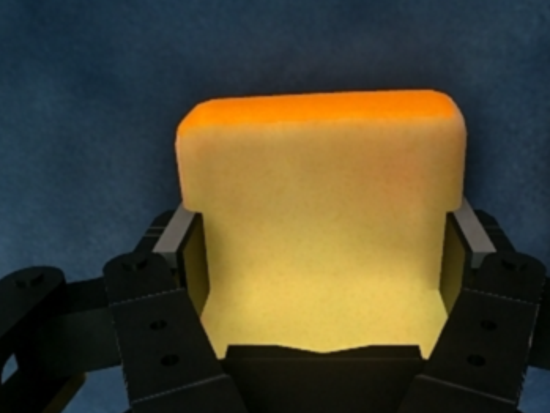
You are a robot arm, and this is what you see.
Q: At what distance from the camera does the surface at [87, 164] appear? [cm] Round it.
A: Around 16 centimeters
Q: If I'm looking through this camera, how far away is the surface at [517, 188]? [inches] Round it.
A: Around 6 inches
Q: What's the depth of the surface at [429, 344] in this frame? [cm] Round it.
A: Around 15 centimeters
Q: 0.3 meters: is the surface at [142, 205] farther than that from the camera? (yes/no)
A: No
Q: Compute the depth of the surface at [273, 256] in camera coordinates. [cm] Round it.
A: Around 14 centimeters
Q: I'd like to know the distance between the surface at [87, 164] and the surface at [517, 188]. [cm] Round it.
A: Around 12 centimeters
